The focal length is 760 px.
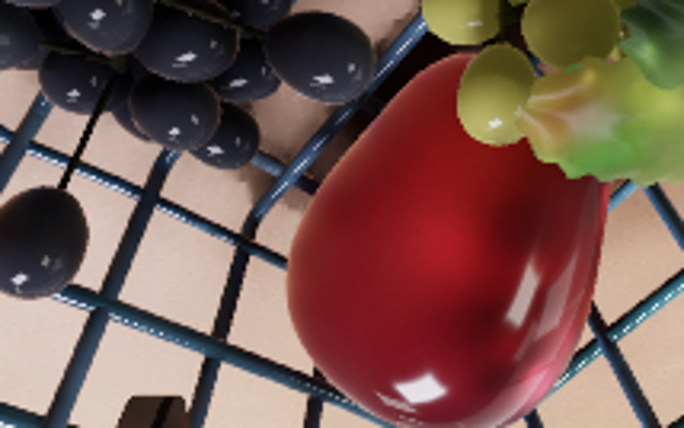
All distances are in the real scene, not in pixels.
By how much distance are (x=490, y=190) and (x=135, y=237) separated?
82mm

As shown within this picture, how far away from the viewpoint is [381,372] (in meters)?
0.153

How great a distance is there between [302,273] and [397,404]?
0.113ft

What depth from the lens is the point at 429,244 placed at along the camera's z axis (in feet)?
0.488

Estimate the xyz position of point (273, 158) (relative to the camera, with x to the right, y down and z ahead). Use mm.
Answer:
(-16, -14, 196)

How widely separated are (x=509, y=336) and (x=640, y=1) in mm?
70

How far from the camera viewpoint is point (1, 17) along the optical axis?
0.135 m

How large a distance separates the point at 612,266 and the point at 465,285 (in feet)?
0.327

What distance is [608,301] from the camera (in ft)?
0.779

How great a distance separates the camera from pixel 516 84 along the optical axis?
135 millimetres

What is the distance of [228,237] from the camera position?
0.195 meters

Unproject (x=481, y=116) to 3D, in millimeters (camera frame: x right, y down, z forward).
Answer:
(26, -18, 137)

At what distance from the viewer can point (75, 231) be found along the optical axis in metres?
0.130

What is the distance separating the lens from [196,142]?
15.4cm

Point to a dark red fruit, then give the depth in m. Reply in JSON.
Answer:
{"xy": [455, 311], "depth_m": 0.148}
